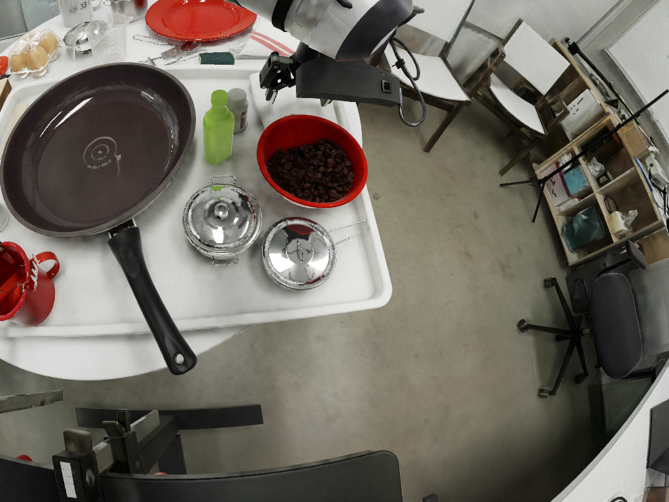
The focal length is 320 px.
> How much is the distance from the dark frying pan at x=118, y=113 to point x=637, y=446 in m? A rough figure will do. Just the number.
1.60
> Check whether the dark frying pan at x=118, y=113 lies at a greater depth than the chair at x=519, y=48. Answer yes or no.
No
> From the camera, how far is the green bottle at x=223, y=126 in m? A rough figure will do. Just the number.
0.38
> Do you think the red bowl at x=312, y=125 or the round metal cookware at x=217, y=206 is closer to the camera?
round metal cookware
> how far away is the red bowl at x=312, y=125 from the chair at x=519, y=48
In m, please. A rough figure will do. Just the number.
1.89
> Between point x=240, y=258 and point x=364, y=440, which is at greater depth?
point x=364, y=440
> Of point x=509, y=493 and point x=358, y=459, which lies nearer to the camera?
point x=358, y=459
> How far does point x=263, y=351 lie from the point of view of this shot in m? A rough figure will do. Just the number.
1.07
